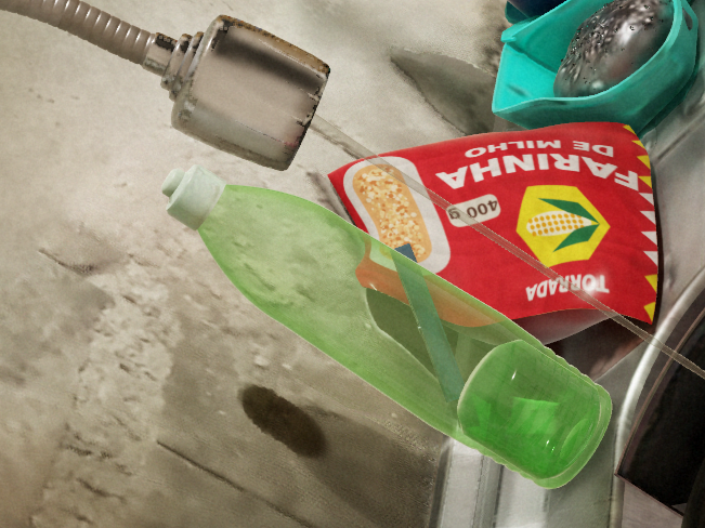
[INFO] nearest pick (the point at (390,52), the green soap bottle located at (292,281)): the green soap bottle located at (292,281)
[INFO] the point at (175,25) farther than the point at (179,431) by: 0.211 meters
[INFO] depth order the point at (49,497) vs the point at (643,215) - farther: the point at (643,215)
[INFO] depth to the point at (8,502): 1.028 meters
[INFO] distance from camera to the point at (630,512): 1.092 meters
